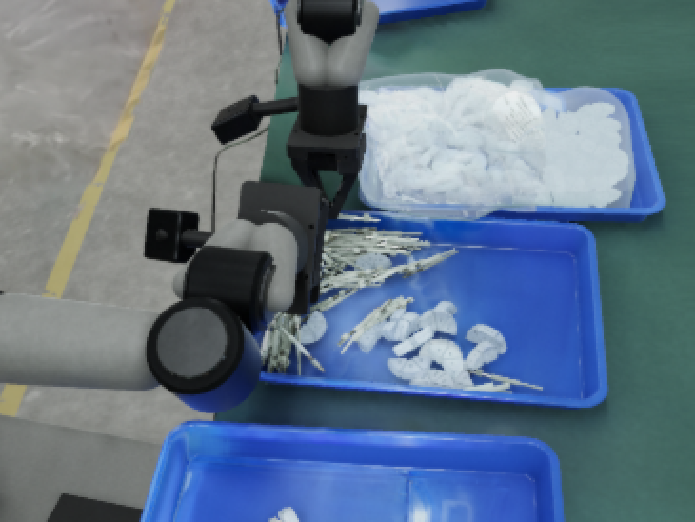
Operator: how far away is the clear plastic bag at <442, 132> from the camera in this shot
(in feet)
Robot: 3.5ft from the camera.
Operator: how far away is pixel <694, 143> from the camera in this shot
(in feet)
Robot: 3.7ft from the camera.
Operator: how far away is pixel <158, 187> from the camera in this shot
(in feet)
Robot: 7.5ft from the camera.
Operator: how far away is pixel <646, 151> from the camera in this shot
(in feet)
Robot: 3.6ft from the camera.
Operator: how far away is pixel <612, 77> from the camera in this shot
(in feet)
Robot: 4.1ft from the camera.
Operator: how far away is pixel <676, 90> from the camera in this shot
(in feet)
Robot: 4.0ft from the camera.
